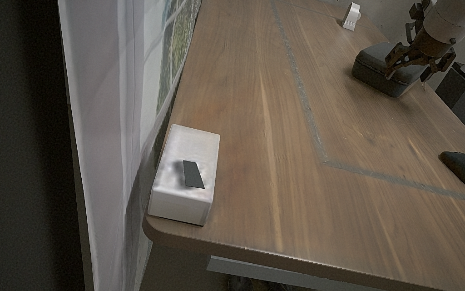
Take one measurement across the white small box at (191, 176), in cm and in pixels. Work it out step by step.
Actual span ≈ 7.0 cm
Opposite edges: (158, 168), (214, 182)
Apparent span = √((214 − 158)² + (182 − 168)²) = 58 px
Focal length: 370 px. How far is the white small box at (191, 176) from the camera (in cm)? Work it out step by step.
Depth = focal length × actual span ÷ apparent span = 370 × 7.0 ÷ 58 = 44.7 cm
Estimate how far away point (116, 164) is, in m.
0.361
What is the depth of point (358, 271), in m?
0.472
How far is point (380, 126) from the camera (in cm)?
82.9
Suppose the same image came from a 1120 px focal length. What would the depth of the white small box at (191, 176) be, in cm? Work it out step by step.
Depth = focal length × actual span ÷ apparent span = 1120 × 7.0 ÷ 58 = 135.2 cm
